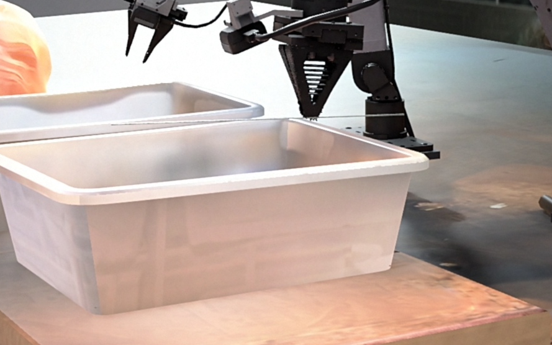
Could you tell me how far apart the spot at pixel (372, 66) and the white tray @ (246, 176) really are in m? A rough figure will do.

0.8

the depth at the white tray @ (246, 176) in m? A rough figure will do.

1.3

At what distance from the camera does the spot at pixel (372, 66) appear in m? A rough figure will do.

2.1

